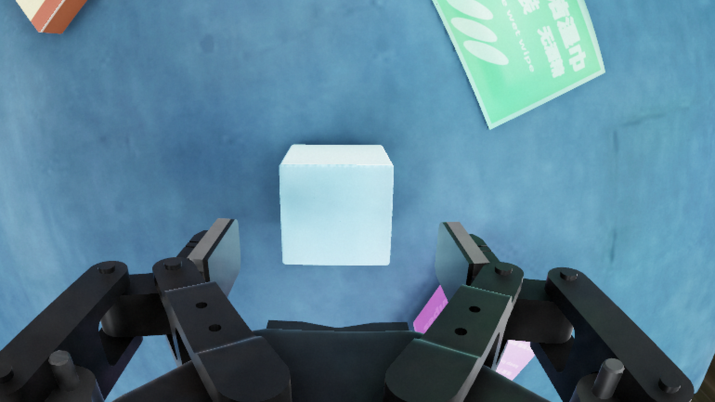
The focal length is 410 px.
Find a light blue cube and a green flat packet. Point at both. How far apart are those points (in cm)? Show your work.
Light blue cube: at (327, 224), depth ≈ 18.2 cm
Green flat packet: at (496, 3), depth ≈ 20.3 cm
Difference in the image plane ≈ 14.5 cm
Depth difference = 20.3 − 18.2 = 2.1 cm
Straight-line distance = √(difference in the image plane² + depth difference²) = √(14.5² + 2.1²) = 14.7 cm
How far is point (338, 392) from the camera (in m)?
0.063
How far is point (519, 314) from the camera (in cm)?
9.7
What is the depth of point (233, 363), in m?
0.058
